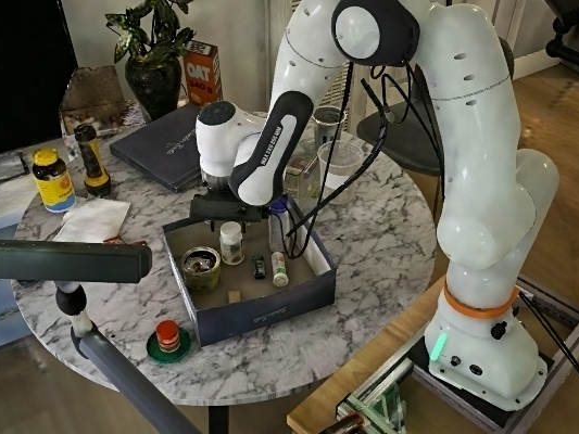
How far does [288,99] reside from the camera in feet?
3.129

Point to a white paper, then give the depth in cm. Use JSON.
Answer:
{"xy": [85, 220], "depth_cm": 153.7}

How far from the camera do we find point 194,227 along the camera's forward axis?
1.406 m

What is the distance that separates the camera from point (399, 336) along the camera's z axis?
1.210 metres

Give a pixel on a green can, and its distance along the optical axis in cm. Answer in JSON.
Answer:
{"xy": [211, 276], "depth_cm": 133.9}

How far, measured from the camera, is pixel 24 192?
1.845 metres

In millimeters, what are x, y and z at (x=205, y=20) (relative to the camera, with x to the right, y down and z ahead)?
(-321, -758, 2337)

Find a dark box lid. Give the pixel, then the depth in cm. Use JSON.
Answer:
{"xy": [143, 149], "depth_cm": 173.2}

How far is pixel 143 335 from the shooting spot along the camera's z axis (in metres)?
1.275

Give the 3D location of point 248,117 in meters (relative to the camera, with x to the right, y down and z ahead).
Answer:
(-0.076, -0.183, 1.118)

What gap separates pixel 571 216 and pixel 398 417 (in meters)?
2.026

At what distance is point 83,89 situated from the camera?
190.9 cm

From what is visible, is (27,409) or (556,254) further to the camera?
(556,254)

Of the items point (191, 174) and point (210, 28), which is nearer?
point (191, 174)

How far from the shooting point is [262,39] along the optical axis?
2.526m

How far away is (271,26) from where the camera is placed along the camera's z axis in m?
2.479

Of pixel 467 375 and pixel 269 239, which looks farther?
pixel 269 239

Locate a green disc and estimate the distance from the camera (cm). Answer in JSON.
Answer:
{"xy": [161, 358], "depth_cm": 122.9}

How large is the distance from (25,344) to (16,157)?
673 millimetres

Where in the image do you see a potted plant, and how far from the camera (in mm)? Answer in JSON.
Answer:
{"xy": [159, 72], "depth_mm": 1908}

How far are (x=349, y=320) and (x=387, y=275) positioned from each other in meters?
0.168

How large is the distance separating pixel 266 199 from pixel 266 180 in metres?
0.041
